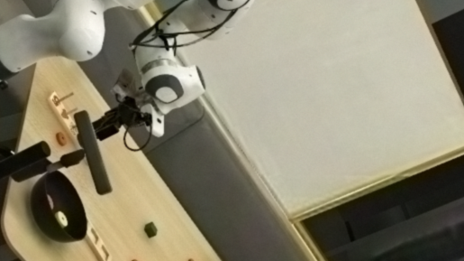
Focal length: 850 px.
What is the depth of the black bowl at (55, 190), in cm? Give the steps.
Actual size ≈ 15.8 cm
Opposite edges: (41, 177), (73, 241)
Apparent size = √((73 − 41)² + (241 − 177)²) = 72 px
Depth = focal length × actual size / apparent size = 850 × 15.8 / 72 = 186.5 cm
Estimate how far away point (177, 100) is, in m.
2.13
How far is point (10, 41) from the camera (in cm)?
184.4
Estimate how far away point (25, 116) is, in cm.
206.7
